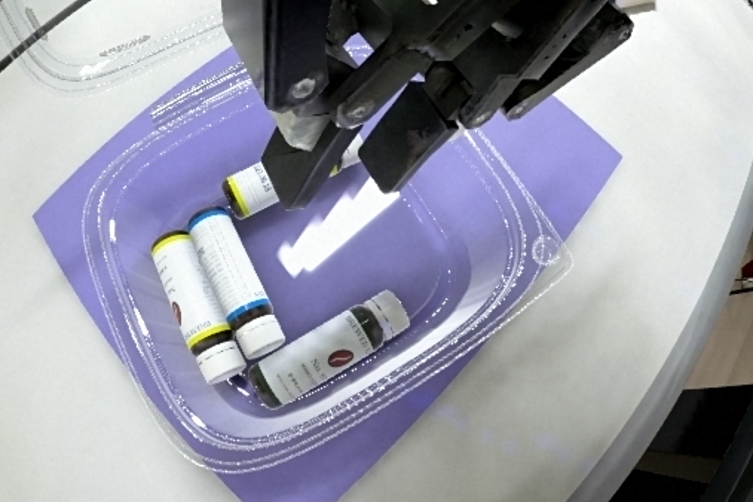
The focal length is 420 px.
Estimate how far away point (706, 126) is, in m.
0.280
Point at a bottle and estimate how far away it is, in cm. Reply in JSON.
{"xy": [230, 274], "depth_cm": 19.0}
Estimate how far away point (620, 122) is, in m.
0.267
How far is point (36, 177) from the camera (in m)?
0.228
